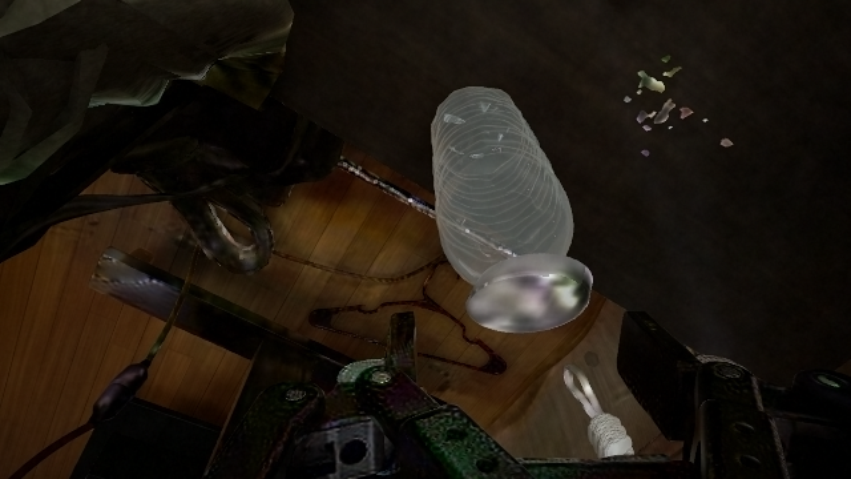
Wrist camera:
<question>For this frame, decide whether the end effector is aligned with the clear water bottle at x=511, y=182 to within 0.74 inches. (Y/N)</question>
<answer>N.</answer>
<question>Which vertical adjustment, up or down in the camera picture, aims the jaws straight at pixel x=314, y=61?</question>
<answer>Up.</answer>
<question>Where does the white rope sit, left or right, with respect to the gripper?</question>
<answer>Right.</answer>
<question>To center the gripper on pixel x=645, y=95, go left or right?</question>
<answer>Right.</answer>
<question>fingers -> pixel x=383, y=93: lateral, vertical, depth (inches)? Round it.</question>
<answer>2 inches to the left / 3 inches up / 8 inches forward.</answer>
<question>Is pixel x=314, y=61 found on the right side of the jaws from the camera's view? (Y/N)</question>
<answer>N.</answer>
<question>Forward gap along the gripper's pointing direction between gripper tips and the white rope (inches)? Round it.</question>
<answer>2 inches.</answer>
